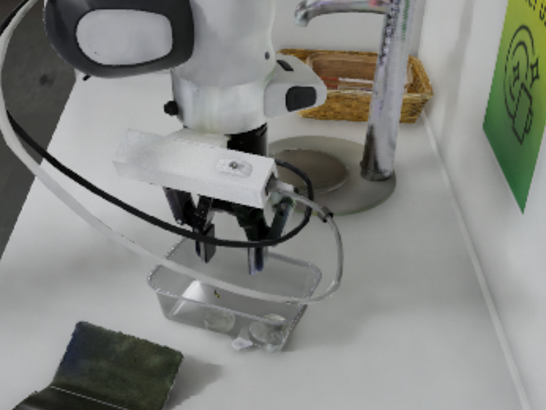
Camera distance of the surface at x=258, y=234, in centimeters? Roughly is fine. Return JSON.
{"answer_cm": 81}
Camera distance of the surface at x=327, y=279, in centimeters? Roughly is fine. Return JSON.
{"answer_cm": 101}
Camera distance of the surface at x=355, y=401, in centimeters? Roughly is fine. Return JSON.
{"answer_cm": 84}
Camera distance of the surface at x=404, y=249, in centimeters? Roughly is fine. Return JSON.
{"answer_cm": 107}
